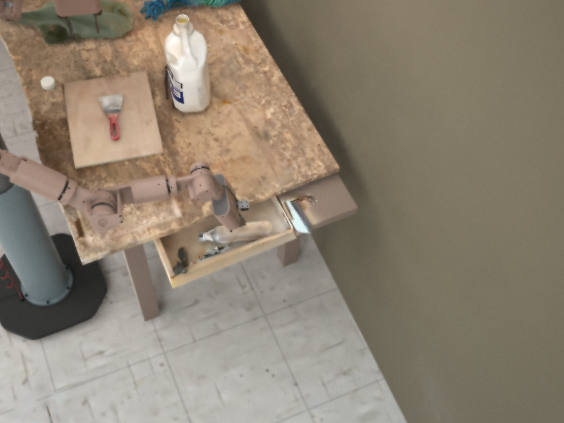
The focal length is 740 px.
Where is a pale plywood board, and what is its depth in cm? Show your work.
Position in the image: (86, 119)
Edges: (68, 126), (154, 111)
Size in the image = √((154 − 68)² + (126 − 111)²) = 87 px
Physical size ≈ 29.2 cm
Depth = focal length × physical size ÷ size in the image = 740 × 29.2 ÷ 87 = 248.4 cm
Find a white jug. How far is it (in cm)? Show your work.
Position in the image: (184, 40)
Edges: (183, 14), (189, 112)
Size in the image = √((189 − 183)² + (112 − 14)²) = 98 px
Physical size ≈ 32.1 cm
Depth = focal length × physical size ÷ size in the image = 740 × 32.1 ÷ 98 = 242.4 cm
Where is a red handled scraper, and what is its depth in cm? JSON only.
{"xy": [110, 106], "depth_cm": 253.4}
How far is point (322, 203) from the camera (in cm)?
243.7
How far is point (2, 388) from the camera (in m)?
2.91
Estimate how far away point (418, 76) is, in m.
1.91
